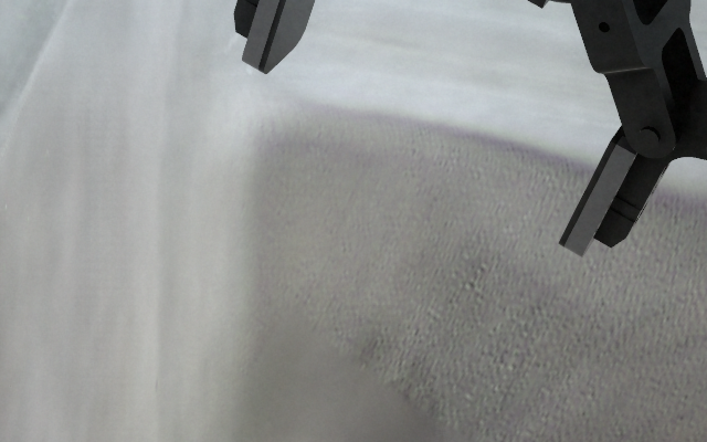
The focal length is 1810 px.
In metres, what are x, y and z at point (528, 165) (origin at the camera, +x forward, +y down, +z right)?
(0.548, -0.017, 0.053)

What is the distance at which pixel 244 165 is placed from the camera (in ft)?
1.83

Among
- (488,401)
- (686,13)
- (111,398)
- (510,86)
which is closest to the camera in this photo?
(686,13)

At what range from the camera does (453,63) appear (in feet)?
1.83

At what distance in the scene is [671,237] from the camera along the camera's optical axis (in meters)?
0.55

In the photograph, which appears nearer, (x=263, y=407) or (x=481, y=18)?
(x=481, y=18)

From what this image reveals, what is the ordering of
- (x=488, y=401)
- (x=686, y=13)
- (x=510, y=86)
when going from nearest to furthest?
(x=686, y=13)
(x=510, y=86)
(x=488, y=401)

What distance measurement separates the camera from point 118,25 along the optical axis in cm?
47.0

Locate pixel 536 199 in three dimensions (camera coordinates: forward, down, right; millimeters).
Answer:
(553, -7, 56)

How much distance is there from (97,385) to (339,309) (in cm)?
10.9

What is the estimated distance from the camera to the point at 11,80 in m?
0.39

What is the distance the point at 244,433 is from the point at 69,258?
0.572 feet

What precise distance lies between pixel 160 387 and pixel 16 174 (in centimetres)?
19.1

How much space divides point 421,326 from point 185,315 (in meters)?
0.08

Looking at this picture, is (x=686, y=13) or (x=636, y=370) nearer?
(x=686, y=13)

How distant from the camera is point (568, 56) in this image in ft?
1.84

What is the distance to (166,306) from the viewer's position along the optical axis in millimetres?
564

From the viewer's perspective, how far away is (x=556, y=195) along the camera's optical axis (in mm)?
552

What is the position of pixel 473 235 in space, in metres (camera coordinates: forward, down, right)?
(0.562, 0.005, 0.037)

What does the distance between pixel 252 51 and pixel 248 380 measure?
17.4 cm

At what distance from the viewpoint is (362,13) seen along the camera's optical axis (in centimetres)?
56.3

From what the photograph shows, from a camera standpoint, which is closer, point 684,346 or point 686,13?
point 686,13

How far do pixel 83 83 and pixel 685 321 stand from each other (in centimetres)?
21.9
